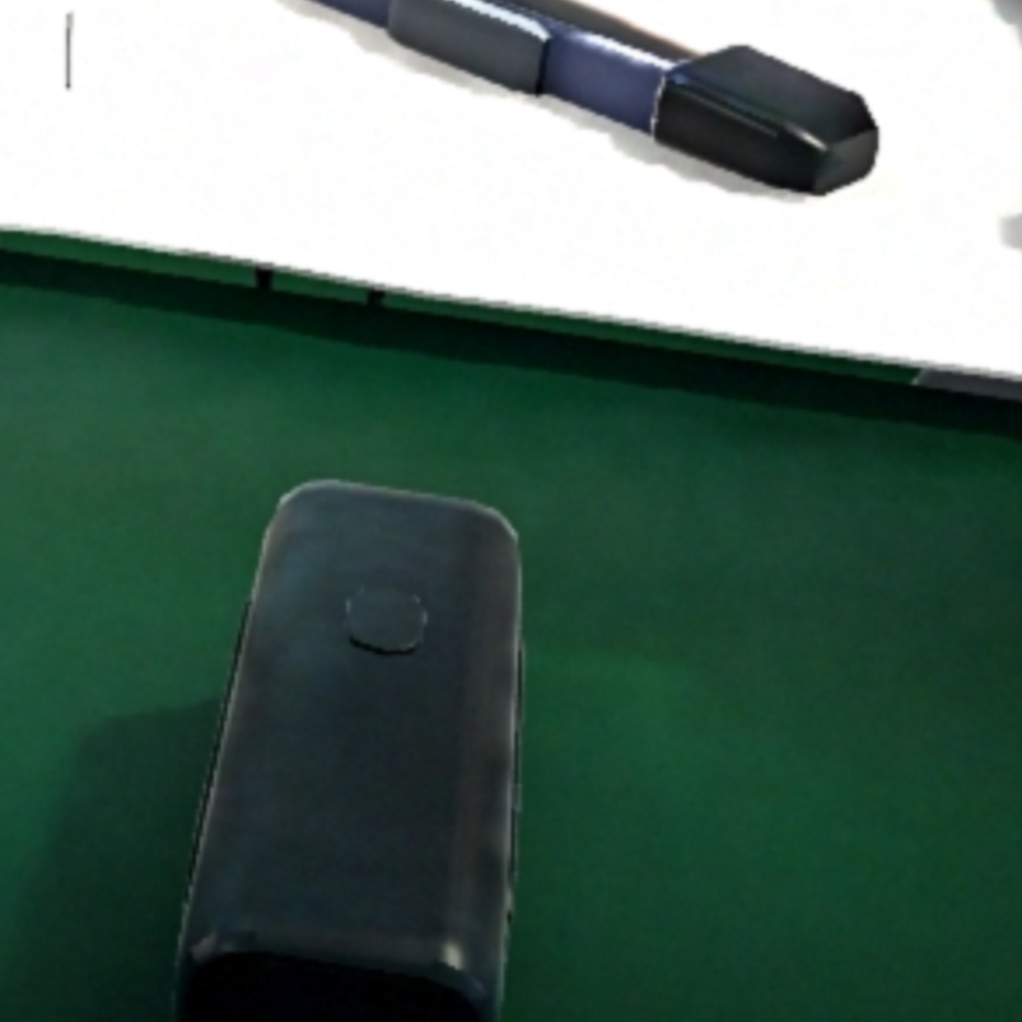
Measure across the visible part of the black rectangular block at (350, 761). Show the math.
True span ≈ 3.3 cm
Endpoints: (214, 746), (521, 780)
Apparent span = √((521 - 214)² + (780 - 746)²) = 309 px
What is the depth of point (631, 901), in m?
0.342
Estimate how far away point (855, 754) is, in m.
0.376
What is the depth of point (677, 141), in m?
0.533
